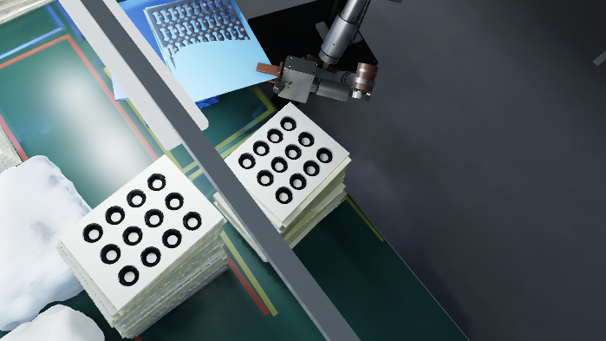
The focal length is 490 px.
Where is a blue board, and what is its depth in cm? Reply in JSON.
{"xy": [203, 52], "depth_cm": 135.5}
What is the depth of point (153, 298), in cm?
123.9
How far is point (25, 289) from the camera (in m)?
1.29
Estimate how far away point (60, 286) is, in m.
1.33
